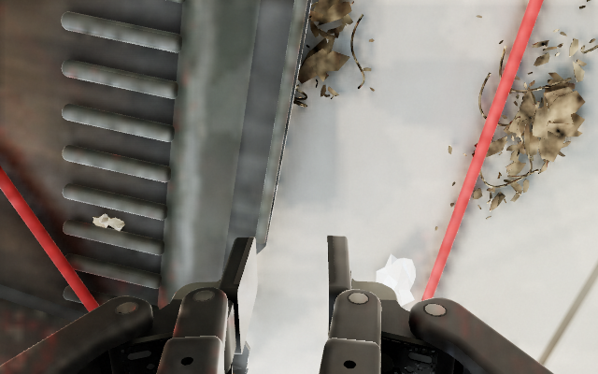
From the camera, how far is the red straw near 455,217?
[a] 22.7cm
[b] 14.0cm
[a] 22.7cm
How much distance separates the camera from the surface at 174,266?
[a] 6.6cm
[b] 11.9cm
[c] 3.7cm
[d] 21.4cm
[d] 21.4cm
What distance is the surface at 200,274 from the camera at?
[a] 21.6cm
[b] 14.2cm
[a] 21.6cm
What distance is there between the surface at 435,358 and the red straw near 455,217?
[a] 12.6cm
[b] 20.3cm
[a] 12.6cm
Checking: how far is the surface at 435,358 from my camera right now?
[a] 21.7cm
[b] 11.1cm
[b] 11.1cm
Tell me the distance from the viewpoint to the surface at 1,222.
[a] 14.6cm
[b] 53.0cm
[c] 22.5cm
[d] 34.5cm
[c] 22.5cm
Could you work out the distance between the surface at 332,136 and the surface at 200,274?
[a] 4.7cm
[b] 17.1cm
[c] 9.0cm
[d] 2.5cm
[c] 9.0cm
